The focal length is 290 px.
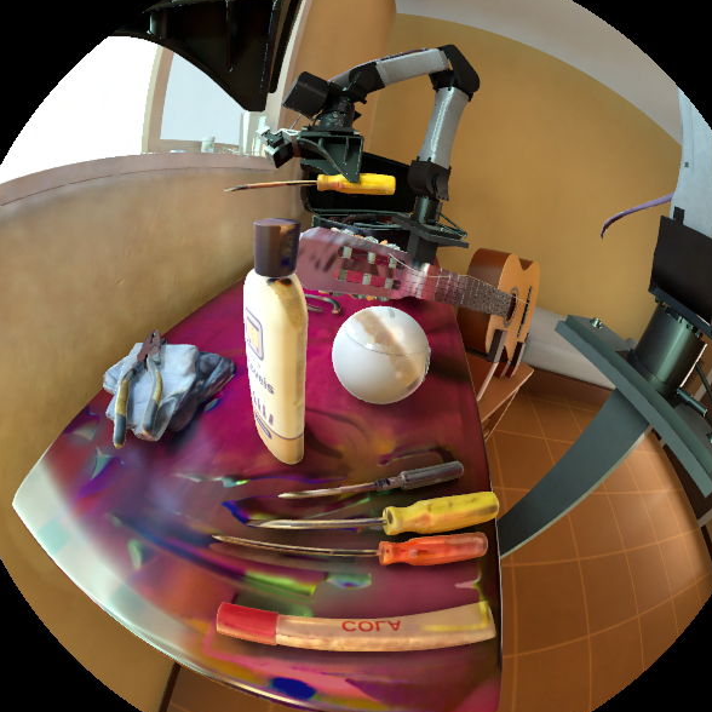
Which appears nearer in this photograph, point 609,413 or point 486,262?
point 609,413

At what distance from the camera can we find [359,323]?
271 millimetres

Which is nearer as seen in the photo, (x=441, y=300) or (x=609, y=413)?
(x=609, y=413)

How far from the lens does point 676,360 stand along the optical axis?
0.12 metres

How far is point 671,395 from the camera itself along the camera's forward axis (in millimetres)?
131

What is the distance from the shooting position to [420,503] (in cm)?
18.4

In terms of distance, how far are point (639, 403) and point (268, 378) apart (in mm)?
289

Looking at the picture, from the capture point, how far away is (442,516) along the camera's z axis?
17.3cm

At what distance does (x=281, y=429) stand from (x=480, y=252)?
0.68 m

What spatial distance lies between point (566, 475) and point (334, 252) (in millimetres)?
372

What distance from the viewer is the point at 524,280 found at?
0.75 metres

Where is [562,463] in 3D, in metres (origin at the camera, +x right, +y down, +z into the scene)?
(0.231, 0.120, 0.247)

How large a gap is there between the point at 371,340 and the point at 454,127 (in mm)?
550

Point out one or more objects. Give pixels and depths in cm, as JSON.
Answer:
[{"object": "cream glue tube", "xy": [448, 627], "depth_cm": 11.3}, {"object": "cream bottle", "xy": [271, 360], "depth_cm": 16.1}, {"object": "white sphere", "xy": [386, 345], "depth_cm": 25.5}, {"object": "medium yellow screwdriver", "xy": [457, 512], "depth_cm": 17.5}, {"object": "orange handled screwdriver", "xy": [391, 553], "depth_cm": 15.4}]

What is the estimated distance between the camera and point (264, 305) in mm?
146

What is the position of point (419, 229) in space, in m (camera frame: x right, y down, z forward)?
(0.131, -0.265, 0.550)

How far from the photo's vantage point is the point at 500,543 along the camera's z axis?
0.32 metres

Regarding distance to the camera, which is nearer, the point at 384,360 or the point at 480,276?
the point at 384,360
